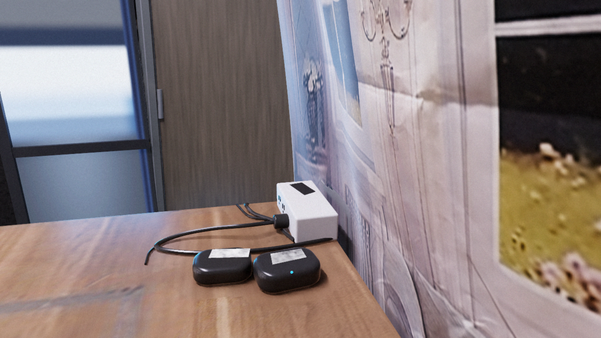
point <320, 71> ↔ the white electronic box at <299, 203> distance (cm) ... 20.7
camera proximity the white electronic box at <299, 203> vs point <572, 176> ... point <572, 176>
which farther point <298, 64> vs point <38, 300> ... point <298, 64>
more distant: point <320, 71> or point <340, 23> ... point <320, 71>
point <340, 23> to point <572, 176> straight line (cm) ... 29.1
